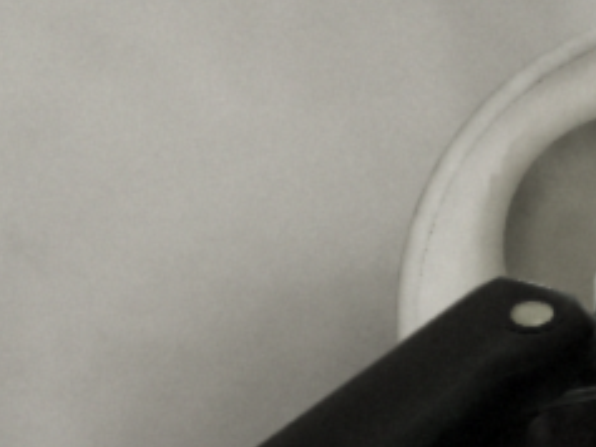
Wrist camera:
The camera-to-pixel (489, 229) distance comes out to 26 centimeters.
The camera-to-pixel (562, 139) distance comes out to 28 centimeters.
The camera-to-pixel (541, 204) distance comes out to 28 centimeters.
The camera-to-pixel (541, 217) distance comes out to 28 centimeters.
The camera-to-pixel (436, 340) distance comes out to 12 centimeters.
